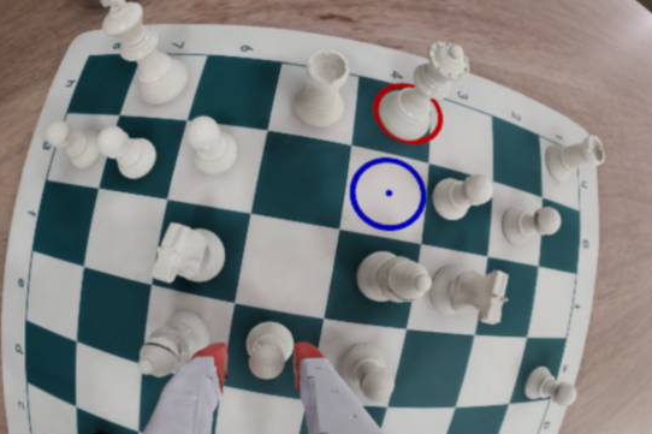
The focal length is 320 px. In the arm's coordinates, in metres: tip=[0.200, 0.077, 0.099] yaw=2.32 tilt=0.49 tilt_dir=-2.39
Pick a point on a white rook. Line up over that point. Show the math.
White rook: pixel (318, 102)
Spot straight below the gripper: (259, 337)
Gap right in the picture ≈ 0.024 m
Gap up in the picture ≈ 0.094 m
Picture right, in the arm's axes = (cos(yaw), sin(yaw)) = (cos(2.32), sin(2.32)) = (-0.681, 0.732)
Picture up, in the arm's axes = (-sin(yaw), cos(yaw)) = (-0.732, -0.681)
Move = gap right × picture right + gap up × picture up = 0.024 × (-0.681, 0.732) + 0.094 × (-0.732, -0.681) = (-0.085, -0.046) m
New position = tip + move = (0.200, 0.077) + (-0.085, -0.046) = (0.115, 0.031) m
Length of the move = √((-0.085)² + (-0.046)²) = 0.097 m
Lined up already (within 0.02 m)? 0.097 ≥ 0.02, so no
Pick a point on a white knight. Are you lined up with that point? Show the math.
White knight: pixel (462, 293)
Spot straight below the gripper: (259, 337)
Gap right in the picture ≈ 0.082 m
Gap up in the picture ≈ 0.014 m
Picture right, in the arm's axes = (cos(yaw), sin(yaw)) = (cos(2.32), sin(2.32)) = (-0.681, 0.732)
Picture up, in the arm's axes = (-sin(yaw), cos(yaw)) = (-0.732, -0.681)
Move = gap right × picture right + gap up × picture up = 0.082 × (-0.681, 0.732) + 0.014 × (-0.732, -0.681) = (-0.066, 0.050) m
New position = tip + move = (0.200, 0.077) + (-0.066, 0.050) = (0.134, 0.127) m
Length of the move = √((-0.066)² + 0.050²) = 0.083 m
Lined up (within 0.02 m)? 0.083 ≥ 0.02, so no
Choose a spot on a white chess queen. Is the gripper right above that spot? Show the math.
White chess queen: pixel (405, 123)
Spot straight below the gripper: (259, 337)
Gap right in the picture ≈ 0.064 m
Gap up in the picture ≈ 0.089 m
Picture right, in the arm's axes = (cos(yaw), sin(yaw)) = (cos(2.32), sin(2.32)) = (-0.681, 0.732)
Picture up, in the arm's axes = (-sin(yaw), cos(yaw)) = (-0.732, -0.681)
Move = gap right × picture right + gap up × picture up = 0.064 × (-0.681, 0.732) + 0.089 × (-0.732, -0.681) = (-0.109, -0.014) m
New position = tip + move = (0.200, 0.077) + (-0.109, -0.014) = (0.091, 0.063) m
Length of the move = √((-0.109)² + (-0.014)²) = 0.110 m
Lined up (within 0.02 m)? 0.110 ≥ 0.02, so no
